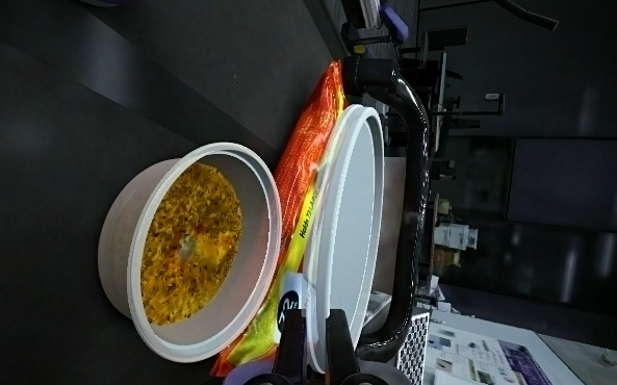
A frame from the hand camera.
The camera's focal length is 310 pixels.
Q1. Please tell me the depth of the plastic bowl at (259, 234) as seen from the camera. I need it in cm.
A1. 23.1 cm from the camera.

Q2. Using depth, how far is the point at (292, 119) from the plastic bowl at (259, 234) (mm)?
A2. 137 mm

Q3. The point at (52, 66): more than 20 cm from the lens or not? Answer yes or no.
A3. No.

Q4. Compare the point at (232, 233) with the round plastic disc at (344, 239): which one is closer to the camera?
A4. The closer one is the round plastic disc at (344, 239).

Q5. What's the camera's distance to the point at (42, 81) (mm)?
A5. About 126 mm from the camera.

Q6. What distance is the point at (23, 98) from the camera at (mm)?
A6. Approximately 121 mm.

